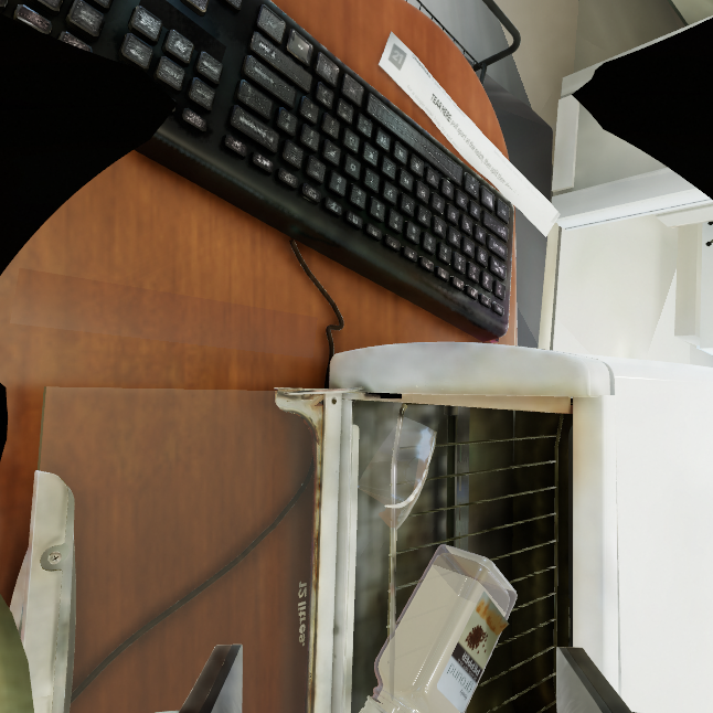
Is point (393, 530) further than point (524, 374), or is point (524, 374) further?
point (393, 530)

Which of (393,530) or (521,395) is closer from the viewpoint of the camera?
(521,395)

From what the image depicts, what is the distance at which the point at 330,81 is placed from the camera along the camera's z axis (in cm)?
39.1

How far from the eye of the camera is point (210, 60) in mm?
325

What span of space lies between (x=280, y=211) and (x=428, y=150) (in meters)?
0.164

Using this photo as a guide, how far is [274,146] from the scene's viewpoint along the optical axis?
349mm

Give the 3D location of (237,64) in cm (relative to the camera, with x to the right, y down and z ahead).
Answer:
(-7.2, -17.7, 34.3)

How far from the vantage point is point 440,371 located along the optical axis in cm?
30.1

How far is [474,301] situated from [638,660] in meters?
0.285

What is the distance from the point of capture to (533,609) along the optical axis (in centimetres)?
48.4

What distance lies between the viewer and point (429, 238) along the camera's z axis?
1.452 feet

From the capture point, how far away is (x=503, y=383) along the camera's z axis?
272 mm

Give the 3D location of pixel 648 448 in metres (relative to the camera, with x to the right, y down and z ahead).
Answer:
(0.136, 0.043, 0.269)

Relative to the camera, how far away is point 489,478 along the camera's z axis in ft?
1.578

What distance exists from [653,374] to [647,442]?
33 mm

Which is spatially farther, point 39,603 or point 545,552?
point 545,552

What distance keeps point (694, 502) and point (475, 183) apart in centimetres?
30.8
